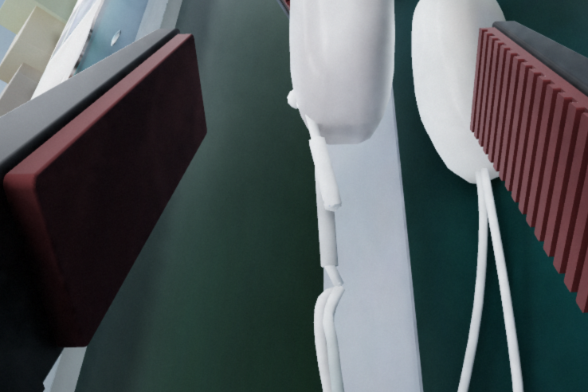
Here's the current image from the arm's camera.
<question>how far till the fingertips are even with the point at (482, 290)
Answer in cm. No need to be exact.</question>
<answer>3 cm forward.</answer>
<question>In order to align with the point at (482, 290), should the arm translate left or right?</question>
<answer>My answer: right.</answer>
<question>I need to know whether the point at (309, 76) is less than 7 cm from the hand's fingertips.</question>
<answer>yes</answer>
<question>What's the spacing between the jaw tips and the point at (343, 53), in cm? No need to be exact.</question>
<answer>3 cm.</answer>
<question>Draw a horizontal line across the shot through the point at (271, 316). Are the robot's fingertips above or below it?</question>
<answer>In the shot, the robot's fingertips are above the point at (271, 316).</answer>
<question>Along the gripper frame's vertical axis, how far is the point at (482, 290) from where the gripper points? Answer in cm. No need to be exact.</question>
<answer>It's 8 cm down.</answer>
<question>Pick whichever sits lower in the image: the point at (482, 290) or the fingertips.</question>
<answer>The point at (482, 290) is lower in the image.</answer>
